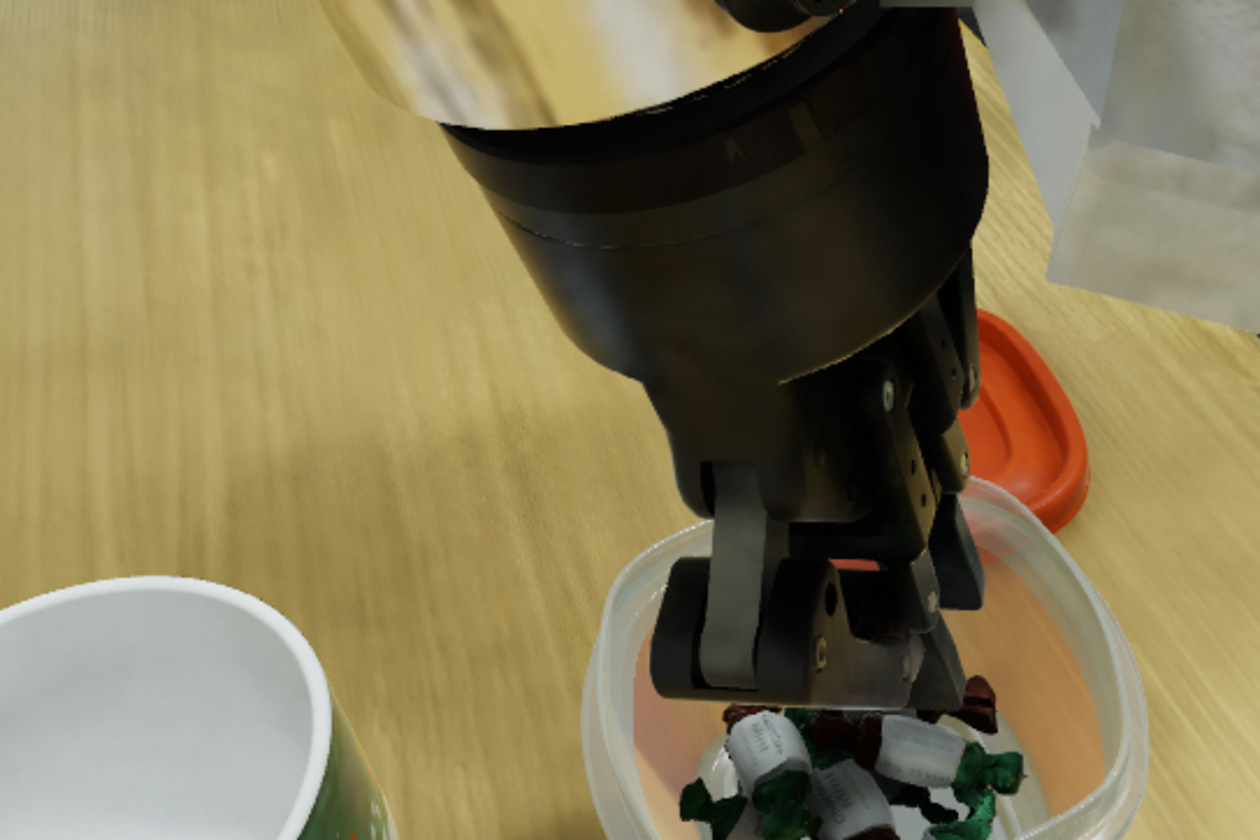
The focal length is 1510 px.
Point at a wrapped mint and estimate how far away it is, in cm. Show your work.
Pixel: (920, 757)
Opposite edges: (812, 722), (1020, 782)
Apparent size = sqrt((1020 - 812)^2 + (782 - 722)^2) = 216 px
Physical size: about 5.3 cm
Distance from the camera = focal length * physical size / apparent size = 1510 * 5.3 / 216 = 37.1 cm
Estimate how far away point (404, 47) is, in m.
0.175
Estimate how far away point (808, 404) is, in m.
0.235
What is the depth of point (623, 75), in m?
0.171
